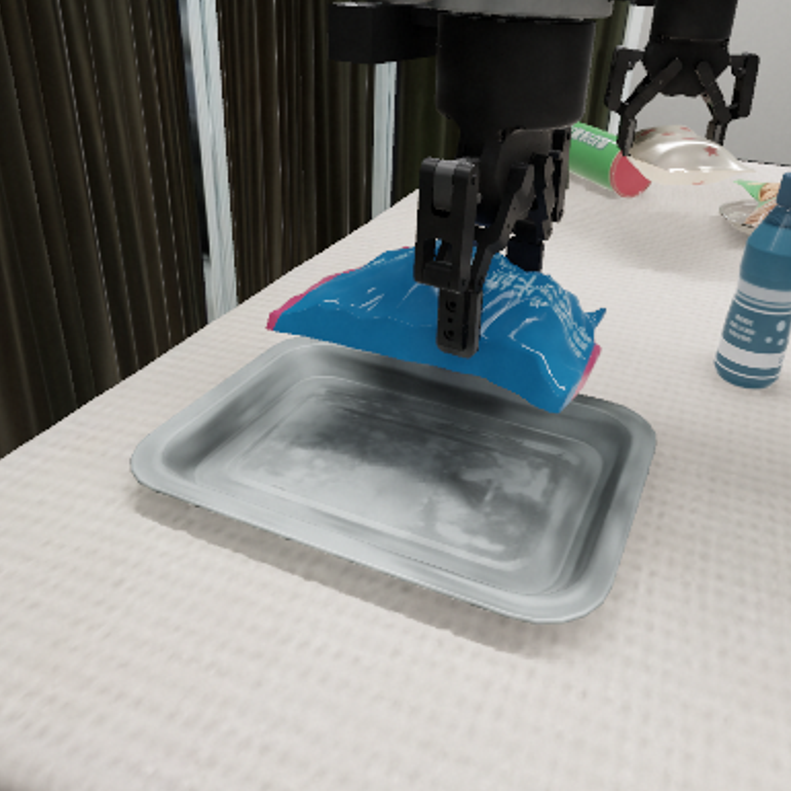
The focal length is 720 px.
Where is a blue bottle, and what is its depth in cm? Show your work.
Pixel: (755, 305)
Endpoints: (741, 388), (790, 209)
Apparent size = sqrt((790 - 741)^2 + (388 - 209)^2) = 186 px
Actual size ≈ 13.1 cm
Distance = focal length * actual size / apparent size = 720 * 13.1 / 186 = 50.7 cm
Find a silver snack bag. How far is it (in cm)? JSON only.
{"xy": [660, 148], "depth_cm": 69.3}
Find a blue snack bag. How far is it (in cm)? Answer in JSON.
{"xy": [385, 307], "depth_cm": 39.6}
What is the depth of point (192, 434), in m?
0.422
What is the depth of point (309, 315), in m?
0.406
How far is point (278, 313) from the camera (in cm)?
41.1
